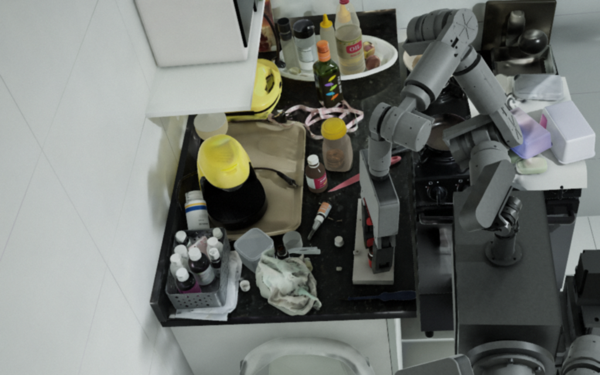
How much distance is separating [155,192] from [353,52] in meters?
0.778

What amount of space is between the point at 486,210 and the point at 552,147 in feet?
2.997

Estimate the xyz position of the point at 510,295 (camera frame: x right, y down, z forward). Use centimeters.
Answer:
(38.8, 19.9, 140.6)

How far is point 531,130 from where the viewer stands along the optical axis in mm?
2092

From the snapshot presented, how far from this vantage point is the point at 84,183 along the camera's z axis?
1.485 meters

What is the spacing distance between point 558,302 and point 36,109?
985 mm

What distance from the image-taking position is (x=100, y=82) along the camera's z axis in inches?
62.84

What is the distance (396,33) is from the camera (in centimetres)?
248.8

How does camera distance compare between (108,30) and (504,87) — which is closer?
(108,30)

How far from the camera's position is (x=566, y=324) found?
5.278 feet

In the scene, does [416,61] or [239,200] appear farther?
[416,61]

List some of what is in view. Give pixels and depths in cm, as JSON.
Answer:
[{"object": "white pill bottle", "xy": [197, 217], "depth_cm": 199.8}, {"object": "black yellow kitchen appliance", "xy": [225, 208], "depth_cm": 204.4}, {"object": "green olive oil bottle", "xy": [323, 77], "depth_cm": 219.9}]

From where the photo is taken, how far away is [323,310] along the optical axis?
183.1 centimetres

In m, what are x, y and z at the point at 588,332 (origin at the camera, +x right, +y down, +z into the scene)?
(0.578, 0.291, 1.528)

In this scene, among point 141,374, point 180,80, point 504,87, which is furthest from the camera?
point 504,87

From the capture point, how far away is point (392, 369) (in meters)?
2.070

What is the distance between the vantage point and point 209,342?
200.3cm

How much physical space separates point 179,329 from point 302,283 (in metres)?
0.356
